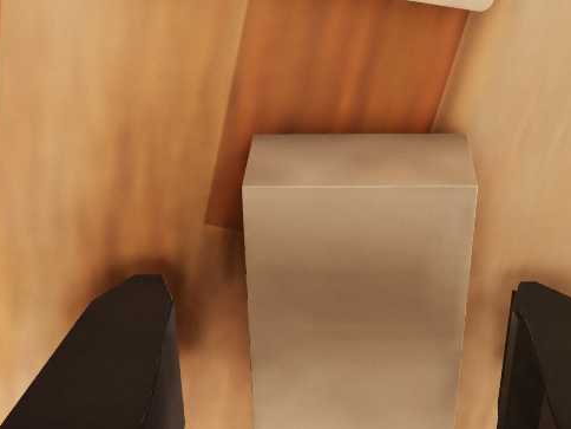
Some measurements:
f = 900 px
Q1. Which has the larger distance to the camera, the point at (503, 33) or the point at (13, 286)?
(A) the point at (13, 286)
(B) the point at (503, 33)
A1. A

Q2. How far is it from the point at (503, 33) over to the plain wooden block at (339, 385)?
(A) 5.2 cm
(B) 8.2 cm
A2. A

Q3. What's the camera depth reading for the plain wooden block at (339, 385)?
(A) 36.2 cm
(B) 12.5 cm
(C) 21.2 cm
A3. B

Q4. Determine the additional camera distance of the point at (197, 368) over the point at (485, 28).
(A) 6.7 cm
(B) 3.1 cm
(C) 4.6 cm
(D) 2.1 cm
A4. B

